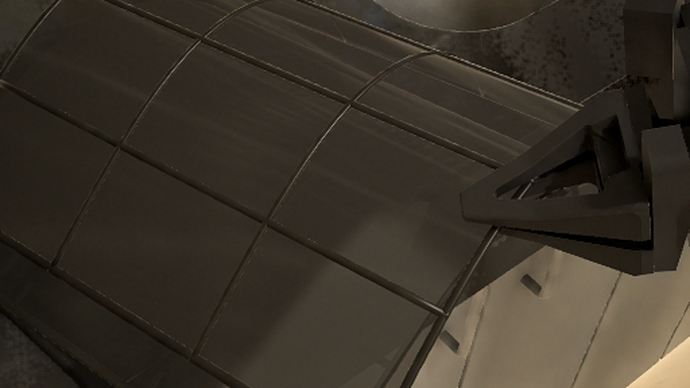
spatial distance the surface at <572, 363> to the surface at <636, 372>: 1 ft.
deeper of the surface at <636, 372> and the surface at <107, 139>: The surface at <636, 372>.
the surface at <651, 334> z distance from camera: 5 ft.
depth reading for the surface at <689, 275>: 4 ft.
